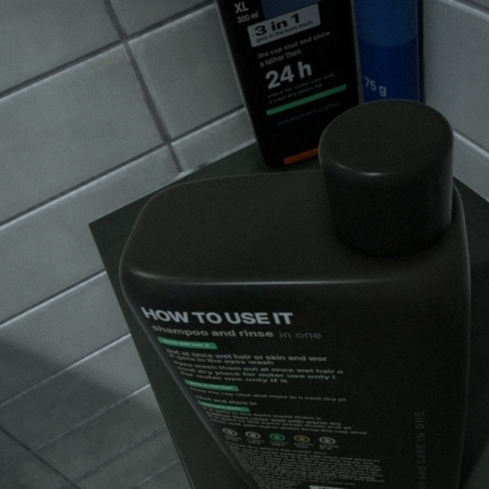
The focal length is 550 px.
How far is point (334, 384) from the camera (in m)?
0.14
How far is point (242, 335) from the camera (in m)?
0.13
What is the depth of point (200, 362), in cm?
14.1
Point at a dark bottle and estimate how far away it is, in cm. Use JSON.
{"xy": [301, 403], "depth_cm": 14.8}
